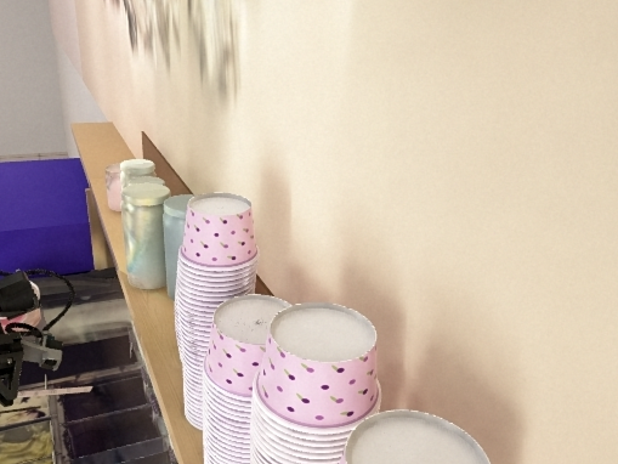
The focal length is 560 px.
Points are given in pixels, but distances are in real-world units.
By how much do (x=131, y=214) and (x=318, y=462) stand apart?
66.1 centimetres

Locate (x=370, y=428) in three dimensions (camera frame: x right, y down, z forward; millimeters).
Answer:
(43, 137, 388)

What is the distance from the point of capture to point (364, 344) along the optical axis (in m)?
0.481

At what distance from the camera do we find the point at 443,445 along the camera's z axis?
37.8 cm

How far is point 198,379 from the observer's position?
2.329 ft

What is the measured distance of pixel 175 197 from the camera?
39.66 inches

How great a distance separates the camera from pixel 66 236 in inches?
64.51

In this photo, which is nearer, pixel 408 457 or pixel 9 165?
pixel 408 457

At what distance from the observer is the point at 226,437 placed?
1.978ft

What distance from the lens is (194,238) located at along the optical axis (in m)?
0.640

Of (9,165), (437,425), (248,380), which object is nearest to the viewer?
(437,425)

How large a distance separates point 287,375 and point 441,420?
12.9cm

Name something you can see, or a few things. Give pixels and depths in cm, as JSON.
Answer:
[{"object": "paper cup", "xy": [325, 340], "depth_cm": 48.1}]

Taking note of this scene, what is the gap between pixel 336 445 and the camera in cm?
46.5

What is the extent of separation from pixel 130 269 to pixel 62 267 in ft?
2.410

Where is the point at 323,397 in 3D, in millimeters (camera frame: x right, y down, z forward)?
(12, 135, 452)

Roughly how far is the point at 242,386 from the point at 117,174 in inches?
36.28

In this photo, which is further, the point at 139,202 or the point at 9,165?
the point at 9,165
